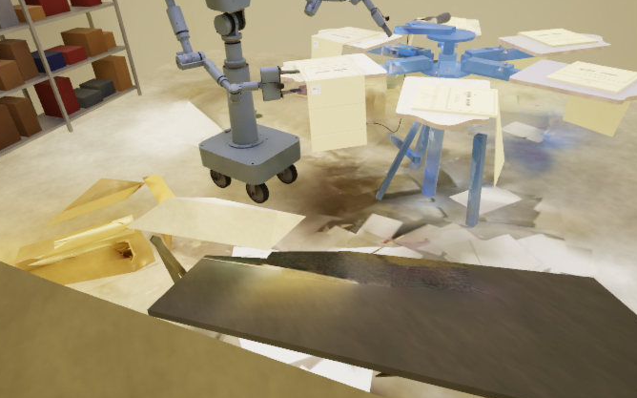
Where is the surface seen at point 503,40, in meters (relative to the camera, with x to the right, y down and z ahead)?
(1.112, -0.949, 2.649)

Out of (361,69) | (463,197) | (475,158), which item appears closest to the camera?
(361,69)

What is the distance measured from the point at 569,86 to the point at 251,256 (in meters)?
1.78

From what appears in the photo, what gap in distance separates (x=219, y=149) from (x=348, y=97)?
105.1cm

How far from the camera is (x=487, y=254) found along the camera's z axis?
242.1 cm

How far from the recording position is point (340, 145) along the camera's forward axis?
2.26 meters

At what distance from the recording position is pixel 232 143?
9.452ft

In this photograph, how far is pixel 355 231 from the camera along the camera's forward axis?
2628mm

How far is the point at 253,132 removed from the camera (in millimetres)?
2844

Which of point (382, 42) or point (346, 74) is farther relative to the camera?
point (382, 42)

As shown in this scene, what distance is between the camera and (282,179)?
310.4 cm

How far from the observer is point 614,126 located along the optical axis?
88.48 inches

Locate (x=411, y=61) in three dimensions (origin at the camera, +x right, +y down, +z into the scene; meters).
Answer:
(0.504, -0.747, 2.383)

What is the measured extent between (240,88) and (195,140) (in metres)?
1.87

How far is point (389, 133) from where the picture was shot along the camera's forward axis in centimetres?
302.5

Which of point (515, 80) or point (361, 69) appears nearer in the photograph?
point (515, 80)

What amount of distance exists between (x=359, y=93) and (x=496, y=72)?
720mm

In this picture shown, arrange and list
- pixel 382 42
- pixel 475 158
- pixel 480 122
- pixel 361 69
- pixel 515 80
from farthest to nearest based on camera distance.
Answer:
pixel 382 42 > pixel 475 158 > pixel 361 69 > pixel 515 80 > pixel 480 122

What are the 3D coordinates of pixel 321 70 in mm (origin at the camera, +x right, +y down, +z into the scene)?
(16, -663, 2241)

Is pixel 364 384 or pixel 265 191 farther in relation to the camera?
pixel 265 191

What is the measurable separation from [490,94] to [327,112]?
0.75m

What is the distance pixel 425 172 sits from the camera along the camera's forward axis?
2.86 m

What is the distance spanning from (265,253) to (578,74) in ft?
5.91
